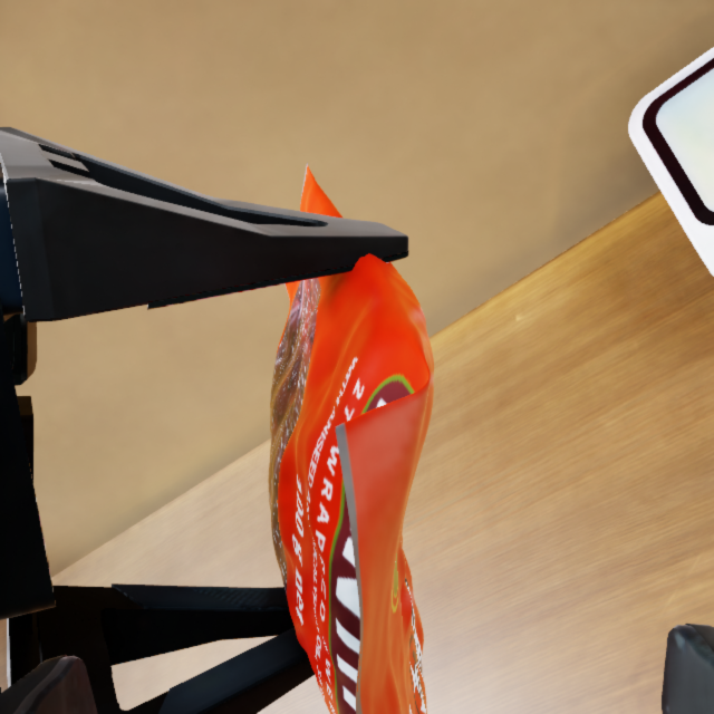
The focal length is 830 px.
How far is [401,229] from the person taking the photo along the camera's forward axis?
0.528 meters

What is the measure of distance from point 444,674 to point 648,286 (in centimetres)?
24.0

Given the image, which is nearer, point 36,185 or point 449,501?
point 36,185

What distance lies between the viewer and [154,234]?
0.416 feet

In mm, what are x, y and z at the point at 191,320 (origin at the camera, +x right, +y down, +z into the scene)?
(-116, -25, 579)

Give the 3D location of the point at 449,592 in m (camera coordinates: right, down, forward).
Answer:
(0.050, 0.128, 0.448)

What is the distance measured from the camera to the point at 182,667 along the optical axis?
22.80 inches

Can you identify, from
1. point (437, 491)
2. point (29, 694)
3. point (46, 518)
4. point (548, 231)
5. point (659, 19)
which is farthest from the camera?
point (46, 518)

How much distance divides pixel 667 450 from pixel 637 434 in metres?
0.020

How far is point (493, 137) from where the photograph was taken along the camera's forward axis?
19.04 inches

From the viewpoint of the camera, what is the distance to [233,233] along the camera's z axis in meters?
0.137

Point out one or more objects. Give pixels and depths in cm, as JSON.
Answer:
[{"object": "red candy bag", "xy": [326, 553], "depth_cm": 13.4}]

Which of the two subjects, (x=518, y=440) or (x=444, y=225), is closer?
(x=518, y=440)

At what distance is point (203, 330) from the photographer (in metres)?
0.587

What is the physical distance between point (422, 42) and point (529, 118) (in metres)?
0.079

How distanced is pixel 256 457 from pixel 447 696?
29.7 centimetres

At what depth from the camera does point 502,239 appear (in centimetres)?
53.6

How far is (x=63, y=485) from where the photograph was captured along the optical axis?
0.711 meters
